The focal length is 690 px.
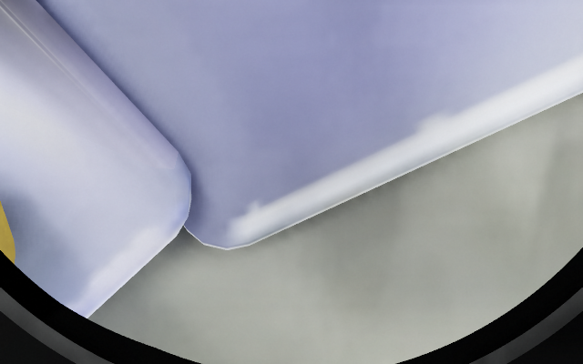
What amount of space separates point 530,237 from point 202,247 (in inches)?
2.72

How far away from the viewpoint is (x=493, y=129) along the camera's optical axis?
11.6 centimetres

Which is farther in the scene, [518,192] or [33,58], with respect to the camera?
[518,192]

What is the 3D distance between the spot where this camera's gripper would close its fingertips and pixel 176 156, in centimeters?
2.5

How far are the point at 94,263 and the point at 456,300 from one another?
8.1cm

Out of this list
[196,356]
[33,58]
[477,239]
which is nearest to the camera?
[33,58]

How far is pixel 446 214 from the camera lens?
0.462ft

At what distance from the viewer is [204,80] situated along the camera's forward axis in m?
0.11

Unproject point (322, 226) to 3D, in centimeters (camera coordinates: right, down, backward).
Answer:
(0.7, 0.9, -14.3)

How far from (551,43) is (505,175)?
0.04 meters

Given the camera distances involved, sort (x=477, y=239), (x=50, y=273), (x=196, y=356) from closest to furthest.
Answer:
(x=50, y=273)
(x=477, y=239)
(x=196, y=356)

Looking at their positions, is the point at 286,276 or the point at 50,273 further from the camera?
the point at 286,276

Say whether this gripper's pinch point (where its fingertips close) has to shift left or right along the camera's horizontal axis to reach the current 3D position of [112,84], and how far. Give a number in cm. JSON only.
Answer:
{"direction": "left", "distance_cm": 3.1}

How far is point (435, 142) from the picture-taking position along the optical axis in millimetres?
117

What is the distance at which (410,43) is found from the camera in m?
0.11

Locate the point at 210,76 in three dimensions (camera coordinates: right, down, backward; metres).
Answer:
(-0.013, -0.017, -0.110)

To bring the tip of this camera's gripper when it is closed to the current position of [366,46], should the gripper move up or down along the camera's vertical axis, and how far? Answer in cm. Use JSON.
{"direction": "up", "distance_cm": 2.7}

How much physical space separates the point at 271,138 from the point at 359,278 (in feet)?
0.16

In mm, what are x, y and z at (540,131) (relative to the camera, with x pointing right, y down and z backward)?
(47, -9, -129)

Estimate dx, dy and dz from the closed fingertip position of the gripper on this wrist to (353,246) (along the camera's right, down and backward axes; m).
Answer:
(0.010, 0.008, -0.040)

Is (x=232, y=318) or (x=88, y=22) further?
(x=232, y=318)

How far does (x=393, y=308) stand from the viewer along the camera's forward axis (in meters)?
0.16

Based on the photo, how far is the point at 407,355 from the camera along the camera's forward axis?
0.17 meters

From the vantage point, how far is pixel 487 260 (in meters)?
0.15

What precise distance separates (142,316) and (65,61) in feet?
0.25

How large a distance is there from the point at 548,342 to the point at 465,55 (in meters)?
0.10

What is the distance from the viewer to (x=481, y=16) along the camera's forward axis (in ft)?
0.34
